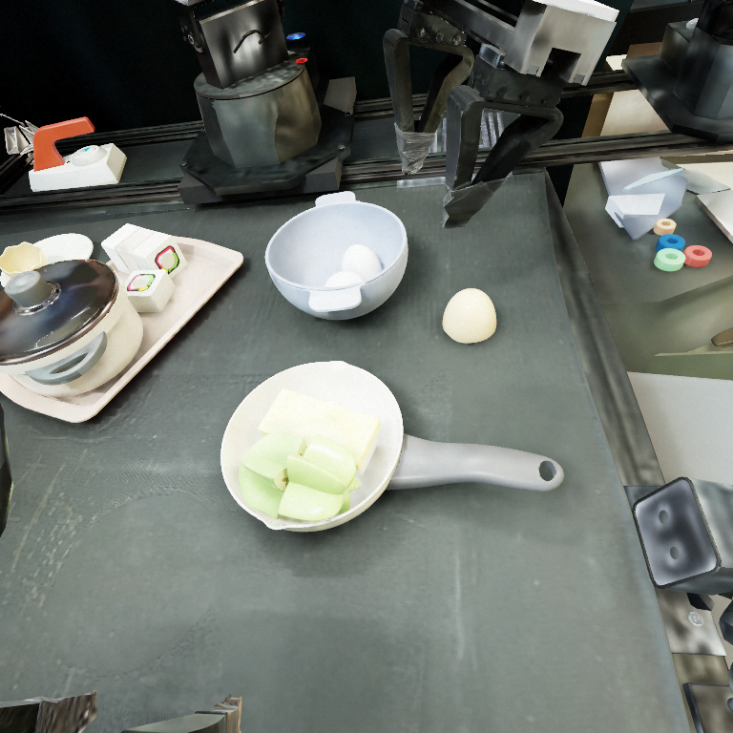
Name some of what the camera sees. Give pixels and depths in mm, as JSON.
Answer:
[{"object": "dark toy pot lid", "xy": [64, 295], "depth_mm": 353}, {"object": "cream-yellow egg", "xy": [461, 322], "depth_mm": 350}, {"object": "cream toy pot", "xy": [96, 351], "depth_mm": 338}, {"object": "blue-grey container", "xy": [329, 236], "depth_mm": 436}]

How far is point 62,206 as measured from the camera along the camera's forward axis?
600mm

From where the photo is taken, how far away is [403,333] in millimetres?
378

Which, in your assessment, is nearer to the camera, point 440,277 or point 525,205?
point 440,277

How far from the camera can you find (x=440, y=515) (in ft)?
0.914

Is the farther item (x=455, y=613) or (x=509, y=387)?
(x=509, y=387)

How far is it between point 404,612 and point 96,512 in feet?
0.715

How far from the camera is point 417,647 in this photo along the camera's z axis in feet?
0.778

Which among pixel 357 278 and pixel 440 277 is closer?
pixel 357 278

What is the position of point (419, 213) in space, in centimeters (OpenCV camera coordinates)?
(5.6, -16.2, 48.4)

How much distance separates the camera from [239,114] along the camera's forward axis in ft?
1.558

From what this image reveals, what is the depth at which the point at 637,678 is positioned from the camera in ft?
0.712

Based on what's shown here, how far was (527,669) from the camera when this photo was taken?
0.225 metres

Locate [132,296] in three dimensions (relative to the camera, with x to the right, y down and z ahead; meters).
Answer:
(-0.216, -0.065, 0.422)

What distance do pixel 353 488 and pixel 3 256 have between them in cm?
47.2

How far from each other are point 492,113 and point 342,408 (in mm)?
515

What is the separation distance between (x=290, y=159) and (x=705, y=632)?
1.741 ft

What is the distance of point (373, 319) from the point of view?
1.292 ft
